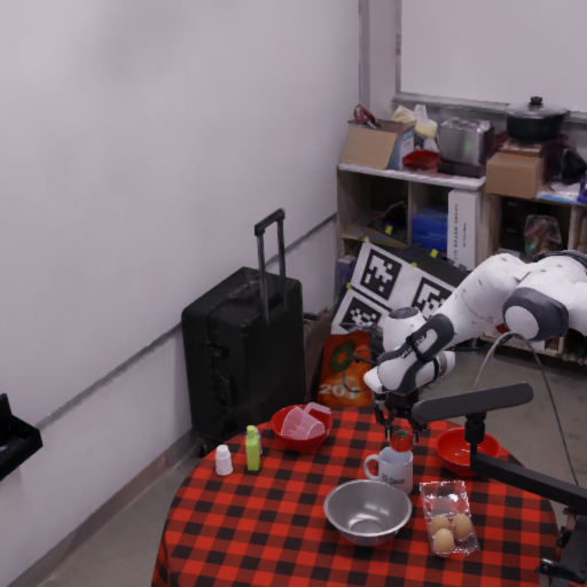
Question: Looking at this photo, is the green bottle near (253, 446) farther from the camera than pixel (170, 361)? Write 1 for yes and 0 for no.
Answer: 0

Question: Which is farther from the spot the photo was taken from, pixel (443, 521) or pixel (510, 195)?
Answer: I'd go with pixel (510, 195).

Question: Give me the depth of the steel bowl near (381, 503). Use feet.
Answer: The steel bowl near (381, 503) sits about 7.5 ft away.

